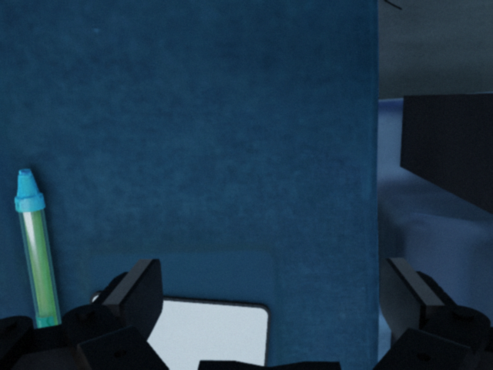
Operator: Would you need to slide right to line up with the spot at [484, 176]?
(1) No (2) Yes
Robot: (2)
Operator: Left or right: where is the spot at [490, 191] relative to the jaws?
(1) left (2) right
Robot: (2)
Operator: How big is the gap between the gripper tips and the spot at [208, 355]?
(1) 18cm (2) 38cm (3) 8cm (4) 83cm
Robot: (2)
Operator: Give the along-axis distance from the fingertip plane to the spot at [490, 191].
(1) 16cm (2) 33cm
Robot: (2)
